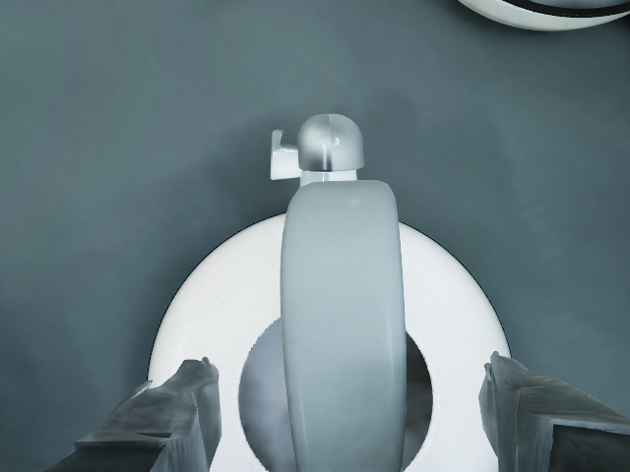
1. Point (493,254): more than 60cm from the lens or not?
No.
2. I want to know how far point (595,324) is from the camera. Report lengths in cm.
25.8
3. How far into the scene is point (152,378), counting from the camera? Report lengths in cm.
21.3
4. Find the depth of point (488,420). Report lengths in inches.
4.8
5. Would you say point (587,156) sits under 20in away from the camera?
Yes.
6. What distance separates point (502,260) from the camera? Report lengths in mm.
261
